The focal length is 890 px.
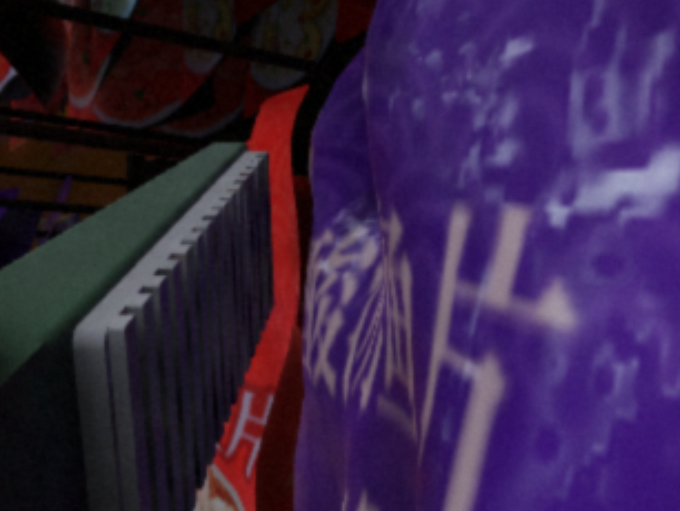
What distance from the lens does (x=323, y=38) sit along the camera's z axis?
0.422 m

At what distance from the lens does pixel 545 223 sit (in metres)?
0.076

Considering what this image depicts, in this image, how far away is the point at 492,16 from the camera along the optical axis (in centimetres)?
9.4

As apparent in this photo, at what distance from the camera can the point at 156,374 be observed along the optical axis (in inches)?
2.55

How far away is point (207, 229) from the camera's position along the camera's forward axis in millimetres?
82

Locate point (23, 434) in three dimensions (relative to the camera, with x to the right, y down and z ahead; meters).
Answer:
(-0.017, 0.010, 0.050)

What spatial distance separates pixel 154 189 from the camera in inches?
3.63

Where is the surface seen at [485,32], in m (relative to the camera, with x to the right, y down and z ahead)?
(0.016, -0.024, 0.095)

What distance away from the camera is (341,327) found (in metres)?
0.148

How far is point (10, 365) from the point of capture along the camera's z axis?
4.9 cm

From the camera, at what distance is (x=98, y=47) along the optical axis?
0.453 metres

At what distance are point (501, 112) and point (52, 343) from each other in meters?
0.052

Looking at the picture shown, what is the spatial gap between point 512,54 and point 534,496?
4.5cm

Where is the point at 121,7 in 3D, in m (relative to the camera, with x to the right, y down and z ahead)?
(-0.097, -0.111, 0.407)
